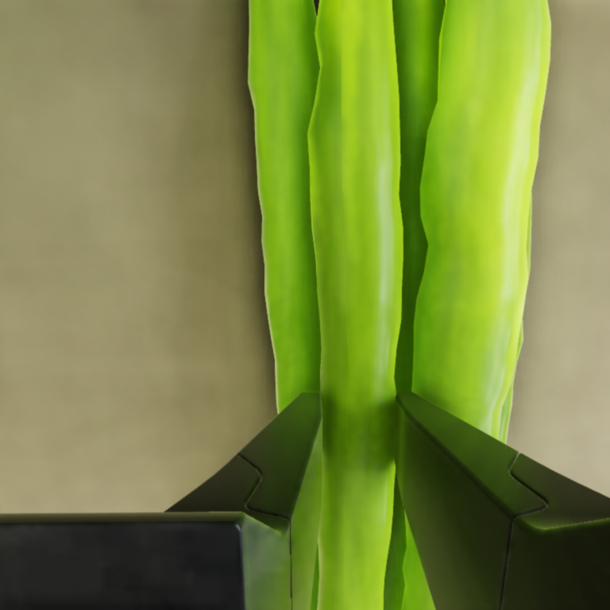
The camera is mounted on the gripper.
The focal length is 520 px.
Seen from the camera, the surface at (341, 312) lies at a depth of 0.097 metres.
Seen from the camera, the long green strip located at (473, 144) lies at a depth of 0.092 metres.
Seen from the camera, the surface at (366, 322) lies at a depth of 0.096 metres.
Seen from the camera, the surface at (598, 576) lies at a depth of 0.043 metres.
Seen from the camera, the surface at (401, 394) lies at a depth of 0.104 metres.
